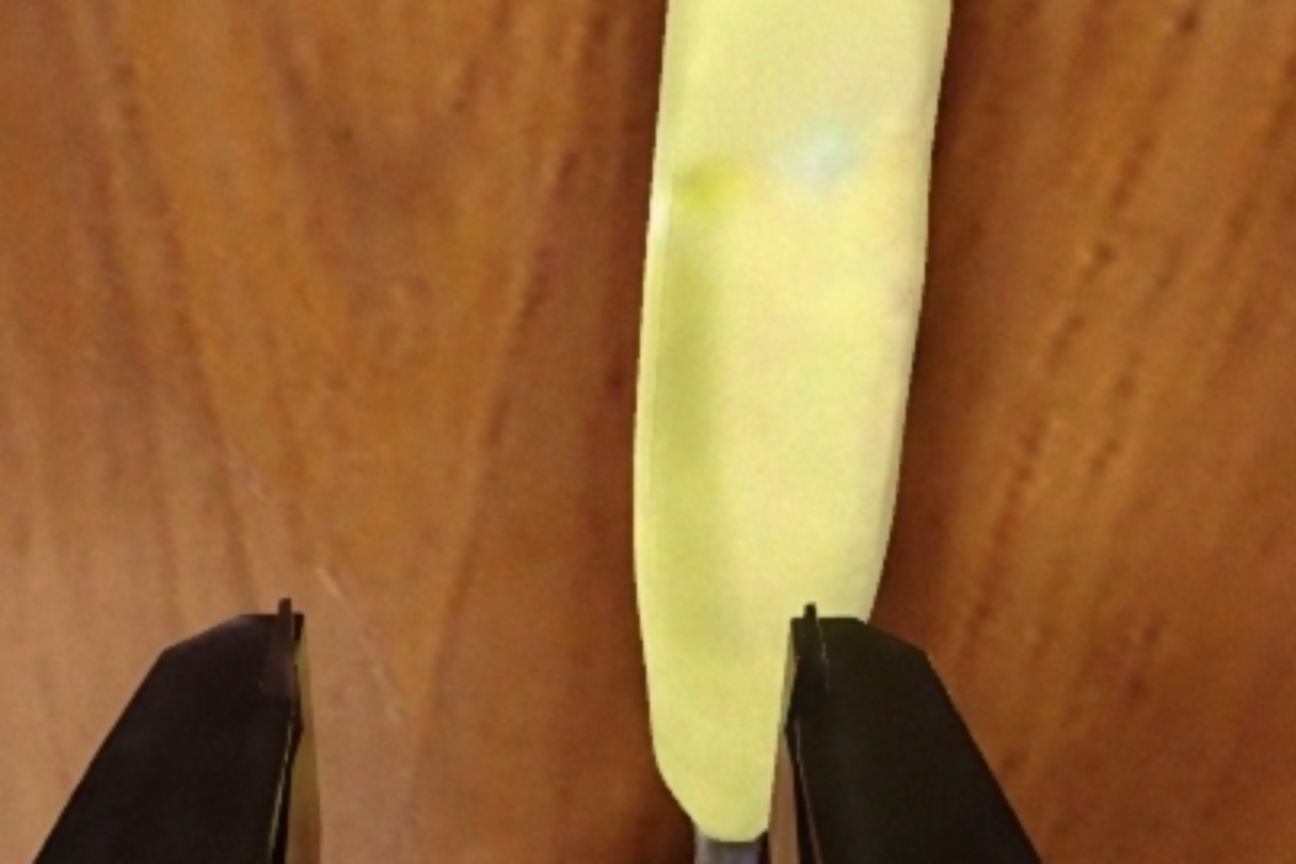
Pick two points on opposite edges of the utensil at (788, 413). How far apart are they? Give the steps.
True size ≈ 2.1 cm
Edges: (637, 396), (902, 426)
Size in the image = √((902 − 637)² + (426 − 396)²) = 267 px
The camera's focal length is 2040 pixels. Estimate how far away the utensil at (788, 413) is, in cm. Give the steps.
Depth = focal length × true size / size in the image = 2040 × 2.1 / 267 = 16.0 cm
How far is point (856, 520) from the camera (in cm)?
16.3
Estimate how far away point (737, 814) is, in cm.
18.6
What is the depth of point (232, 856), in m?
0.125
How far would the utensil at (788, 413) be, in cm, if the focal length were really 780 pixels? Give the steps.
Depth = focal length × true size / size in the image = 780 × 2.1 / 267 = 6.1 cm
